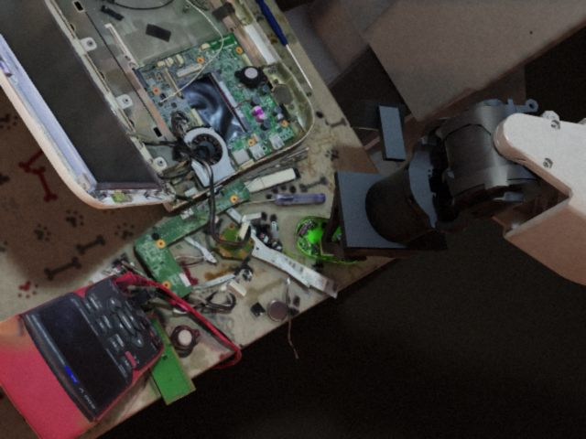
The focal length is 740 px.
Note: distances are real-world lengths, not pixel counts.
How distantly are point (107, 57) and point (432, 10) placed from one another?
1.678 feet

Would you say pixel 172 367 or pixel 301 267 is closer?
pixel 172 367

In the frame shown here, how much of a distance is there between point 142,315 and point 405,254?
0.755 feet

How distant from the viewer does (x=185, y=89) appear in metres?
0.70

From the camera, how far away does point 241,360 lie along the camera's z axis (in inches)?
56.62

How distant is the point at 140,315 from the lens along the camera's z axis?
0.59m

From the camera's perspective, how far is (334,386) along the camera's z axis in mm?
1514

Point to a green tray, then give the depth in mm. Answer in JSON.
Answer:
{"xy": [310, 235], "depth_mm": 724}

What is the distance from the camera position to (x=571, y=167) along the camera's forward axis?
481 millimetres

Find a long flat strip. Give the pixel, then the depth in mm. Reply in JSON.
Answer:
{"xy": [289, 269], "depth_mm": 694}

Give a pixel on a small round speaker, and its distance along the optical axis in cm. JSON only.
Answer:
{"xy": [179, 341], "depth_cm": 62.6}

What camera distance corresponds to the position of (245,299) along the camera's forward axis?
675 mm

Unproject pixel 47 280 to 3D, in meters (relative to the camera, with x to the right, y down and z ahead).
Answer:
(-0.200, 0.049, 0.600)

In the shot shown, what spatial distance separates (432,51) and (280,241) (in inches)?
18.29

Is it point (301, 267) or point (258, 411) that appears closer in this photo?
point (301, 267)

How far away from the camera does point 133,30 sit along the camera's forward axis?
0.70 m

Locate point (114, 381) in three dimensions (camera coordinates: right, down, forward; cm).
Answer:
(-11.8, 10.8, 48.9)

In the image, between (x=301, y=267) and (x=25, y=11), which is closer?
(x=25, y=11)

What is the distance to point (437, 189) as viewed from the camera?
587mm

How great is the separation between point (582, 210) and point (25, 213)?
428 mm

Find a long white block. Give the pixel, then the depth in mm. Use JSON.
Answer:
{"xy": [283, 175], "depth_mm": 724}
